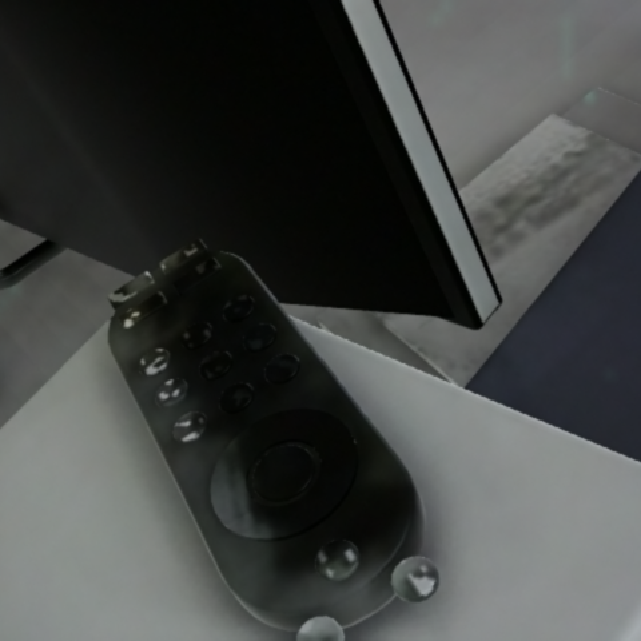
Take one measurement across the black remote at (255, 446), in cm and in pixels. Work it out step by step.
Physical size ≈ 3.8 cm
Endpoints: (177, 486), (353, 398)
Apparent size = √((353 − 177)² + (486 − 398)²) = 197 px
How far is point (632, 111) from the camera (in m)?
0.451
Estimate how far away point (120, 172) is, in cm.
37.0
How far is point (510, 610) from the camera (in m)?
0.174
